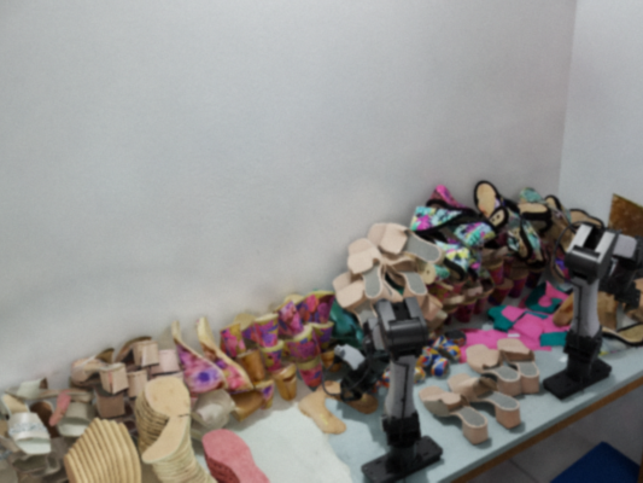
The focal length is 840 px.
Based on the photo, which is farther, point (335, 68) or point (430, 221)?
point (430, 221)

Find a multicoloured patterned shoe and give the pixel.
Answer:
(438, 221)

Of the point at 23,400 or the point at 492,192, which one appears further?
the point at 492,192

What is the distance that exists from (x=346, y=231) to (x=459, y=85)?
542mm

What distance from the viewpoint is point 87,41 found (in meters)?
1.839

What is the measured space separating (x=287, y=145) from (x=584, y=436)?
1738mm

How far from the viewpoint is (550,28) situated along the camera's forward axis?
101.29 inches

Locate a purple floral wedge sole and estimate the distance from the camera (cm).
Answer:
[196,371], 209.1 cm

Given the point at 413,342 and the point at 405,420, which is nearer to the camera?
the point at 413,342

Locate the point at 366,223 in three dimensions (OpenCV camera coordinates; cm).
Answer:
(13.2, -5.2, 247.7)

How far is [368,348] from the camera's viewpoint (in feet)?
6.693

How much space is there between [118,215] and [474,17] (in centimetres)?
114.7

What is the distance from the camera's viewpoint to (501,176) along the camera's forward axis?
2.712 m

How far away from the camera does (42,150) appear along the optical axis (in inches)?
74.02

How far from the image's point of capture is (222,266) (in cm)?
226.1

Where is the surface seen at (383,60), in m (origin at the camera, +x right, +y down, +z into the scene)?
(0.167, -0.490, 2.281)

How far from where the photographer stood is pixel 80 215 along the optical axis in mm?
1987

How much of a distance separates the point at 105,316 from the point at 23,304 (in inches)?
8.23

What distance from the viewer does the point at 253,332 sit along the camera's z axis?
2.196m

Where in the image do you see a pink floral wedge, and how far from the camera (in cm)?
(288, 326), 219.6 cm
